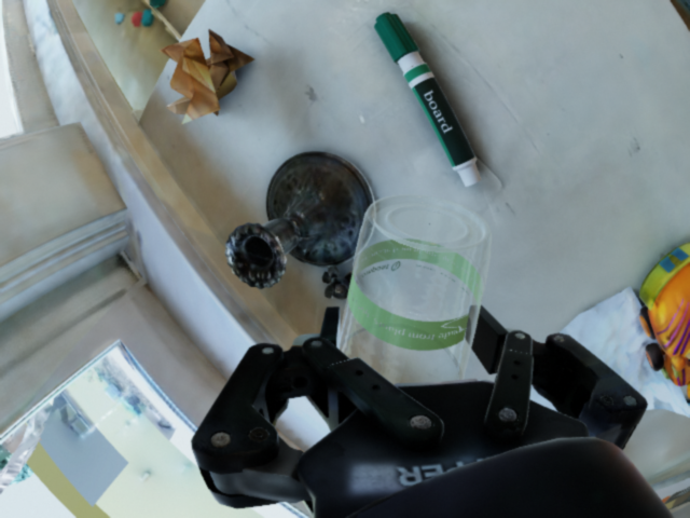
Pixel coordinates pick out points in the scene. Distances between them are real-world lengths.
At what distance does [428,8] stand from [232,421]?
9.43 inches

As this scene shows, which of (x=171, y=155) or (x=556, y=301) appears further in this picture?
(x=171, y=155)

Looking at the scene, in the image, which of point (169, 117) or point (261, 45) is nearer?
point (261, 45)

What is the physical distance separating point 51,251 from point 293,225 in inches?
8.11

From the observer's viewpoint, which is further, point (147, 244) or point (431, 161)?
point (147, 244)

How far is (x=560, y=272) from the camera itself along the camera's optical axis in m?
0.19

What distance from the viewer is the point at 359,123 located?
20.3cm

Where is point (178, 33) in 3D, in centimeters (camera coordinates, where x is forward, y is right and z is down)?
(42.7, -32.5, -43.9)

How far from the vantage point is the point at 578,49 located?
125 mm

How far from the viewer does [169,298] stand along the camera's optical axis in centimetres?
25.5

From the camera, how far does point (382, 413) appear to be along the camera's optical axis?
7.2 centimetres

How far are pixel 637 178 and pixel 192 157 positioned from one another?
378 millimetres

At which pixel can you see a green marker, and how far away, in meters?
(437, 114), 0.167 meters

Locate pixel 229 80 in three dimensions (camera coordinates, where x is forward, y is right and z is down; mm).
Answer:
(207, -93, -143)

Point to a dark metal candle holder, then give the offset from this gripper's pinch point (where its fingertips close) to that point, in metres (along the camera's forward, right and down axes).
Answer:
(308, 187), offset (0.053, -0.059, -0.086)

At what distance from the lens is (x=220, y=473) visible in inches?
2.37

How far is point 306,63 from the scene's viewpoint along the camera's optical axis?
0.642 feet

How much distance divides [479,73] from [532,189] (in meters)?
0.08

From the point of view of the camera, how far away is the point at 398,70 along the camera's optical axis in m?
0.18
